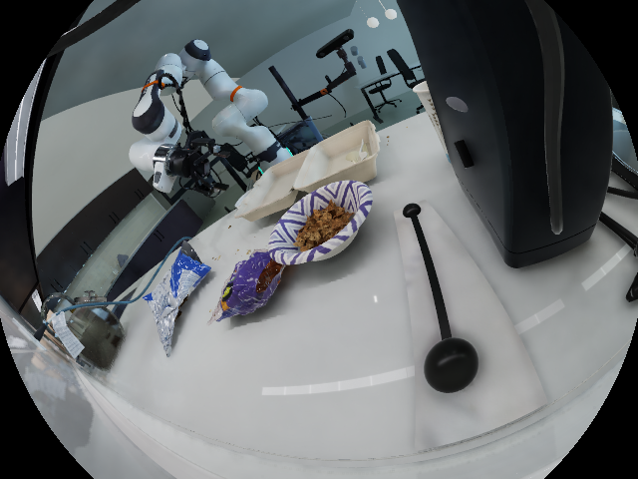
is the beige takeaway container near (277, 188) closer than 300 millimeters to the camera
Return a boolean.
false
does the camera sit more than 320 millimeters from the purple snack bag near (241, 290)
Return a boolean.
false
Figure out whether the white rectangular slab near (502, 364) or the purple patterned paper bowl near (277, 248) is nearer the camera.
Pretty sure it's the white rectangular slab.
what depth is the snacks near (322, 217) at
Close to 297 millimeters.
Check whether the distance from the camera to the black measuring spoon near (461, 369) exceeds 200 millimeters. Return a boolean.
false
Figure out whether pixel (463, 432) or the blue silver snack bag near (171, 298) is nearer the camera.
It's pixel (463, 432).
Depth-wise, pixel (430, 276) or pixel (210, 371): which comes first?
Pixel (430, 276), by the look of it.
